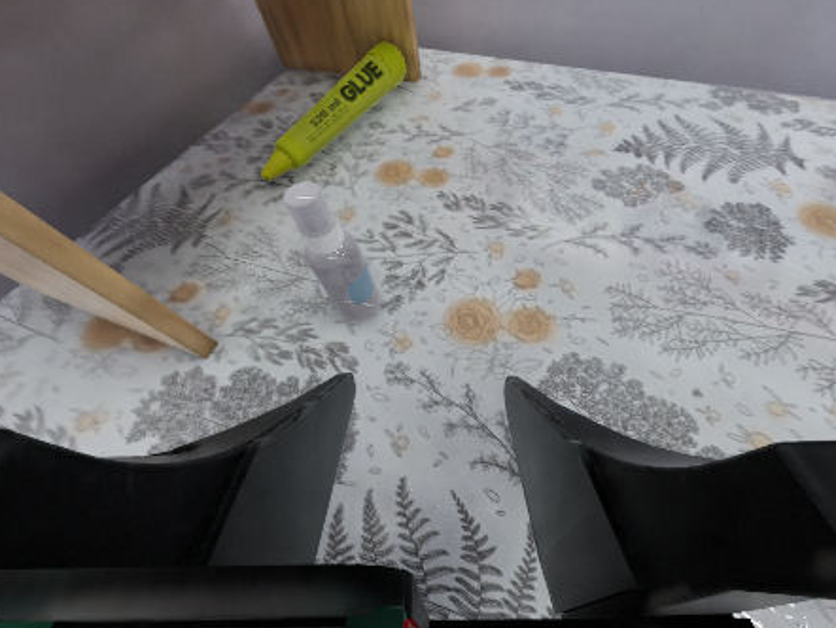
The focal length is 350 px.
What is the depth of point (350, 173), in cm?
34.8
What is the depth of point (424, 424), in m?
0.22
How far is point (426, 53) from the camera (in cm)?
46.7
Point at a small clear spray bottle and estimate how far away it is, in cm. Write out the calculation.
Pixel: (347, 263)
Opposite edges: (319, 281), (364, 259)
Size in pixels = sqrt((364 - 319)^2 + (281 - 259)^2) = 50 px
True size ≈ 3.0 cm
Distance from the camera = focal length * true size / size in pixels = 350 * 3.0 / 50 = 21.0 cm
